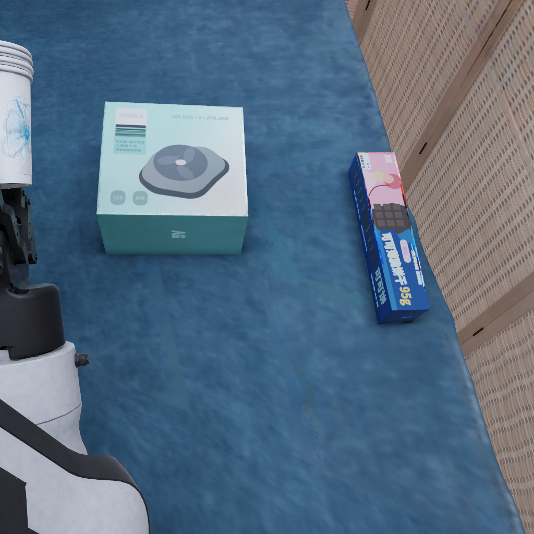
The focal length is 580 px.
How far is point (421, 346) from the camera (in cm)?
70.9
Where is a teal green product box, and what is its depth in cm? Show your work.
Position in the image: (177, 206)
Edge pixels: (172, 104), (172, 254)
Apparent size = 254 - 104 = 150 px
True size ≈ 18.3 cm
Depth = focal length · true size / apparent size = 580 · 18.3 / 150 = 70.8 cm
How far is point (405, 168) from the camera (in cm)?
161.9
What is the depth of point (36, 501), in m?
0.282
